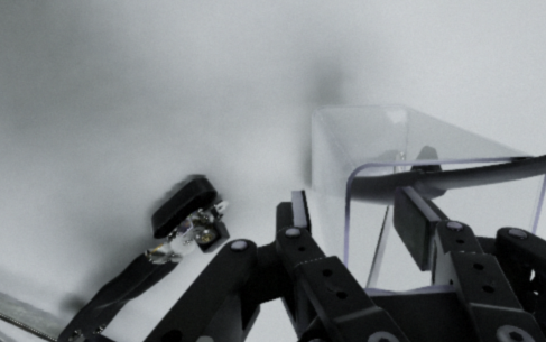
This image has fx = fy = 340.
more distant: the black ladle @ (432, 182) or point (389, 296)	black ladle @ (432, 182)
distance camera to the black can opener @ (147, 269) (millimeters)	329
more distant: point (524, 247) or point (521, 329)	point (524, 247)
closer: point (542, 261) or point (386, 317)	point (386, 317)
foreground pick, point (192, 338) vs point (409, 178)	point (192, 338)
d(the black ladle @ (432, 182), the black can opener @ (147, 269)) (millimeters)	259
